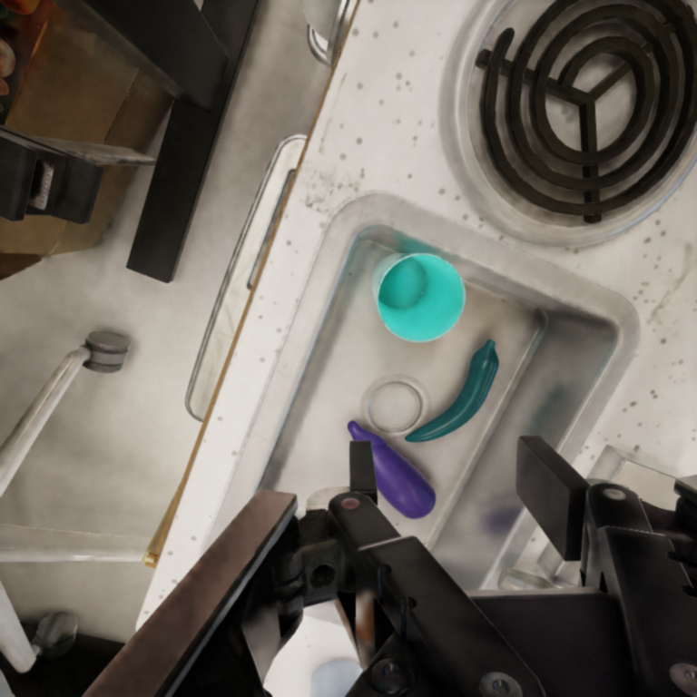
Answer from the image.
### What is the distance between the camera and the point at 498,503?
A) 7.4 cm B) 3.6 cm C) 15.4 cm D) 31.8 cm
D) 31.8 cm

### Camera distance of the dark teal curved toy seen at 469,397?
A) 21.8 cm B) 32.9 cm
B) 32.9 cm

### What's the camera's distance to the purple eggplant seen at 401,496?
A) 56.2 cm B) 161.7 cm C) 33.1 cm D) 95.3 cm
C) 33.1 cm

